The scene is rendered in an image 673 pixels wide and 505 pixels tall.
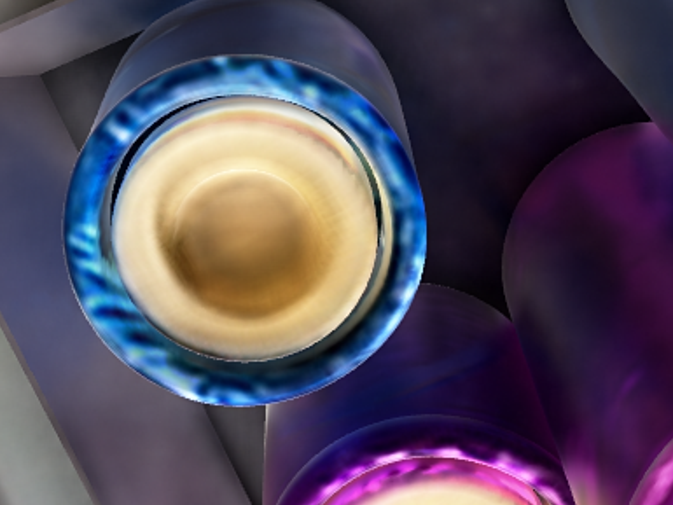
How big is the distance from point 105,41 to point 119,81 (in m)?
0.03

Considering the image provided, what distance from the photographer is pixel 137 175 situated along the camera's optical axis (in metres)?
0.21

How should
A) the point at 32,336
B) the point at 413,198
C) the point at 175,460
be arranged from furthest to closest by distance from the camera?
1. the point at 175,460
2. the point at 32,336
3. the point at 413,198

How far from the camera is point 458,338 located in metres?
0.26

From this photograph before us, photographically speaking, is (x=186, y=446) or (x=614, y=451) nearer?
(x=614, y=451)

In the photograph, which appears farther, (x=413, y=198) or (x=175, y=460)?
(x=175, y=460)

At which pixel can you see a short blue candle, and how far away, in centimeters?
[193, 271], 22.4 centimeters

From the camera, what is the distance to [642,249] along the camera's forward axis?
22.0 cm

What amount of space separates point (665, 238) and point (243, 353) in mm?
62

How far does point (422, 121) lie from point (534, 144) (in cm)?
2.0

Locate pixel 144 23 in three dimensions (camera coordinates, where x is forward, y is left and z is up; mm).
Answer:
(259, 32, 38)

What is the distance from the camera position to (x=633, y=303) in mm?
209

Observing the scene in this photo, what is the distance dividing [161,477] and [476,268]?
0.218 feet

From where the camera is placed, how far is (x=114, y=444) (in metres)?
0.26

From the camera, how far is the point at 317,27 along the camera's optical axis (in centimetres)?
24.1

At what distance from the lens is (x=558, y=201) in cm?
25.5

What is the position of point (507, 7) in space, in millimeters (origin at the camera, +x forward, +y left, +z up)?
(264, -29, 42)

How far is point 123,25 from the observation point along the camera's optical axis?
0.26 metres
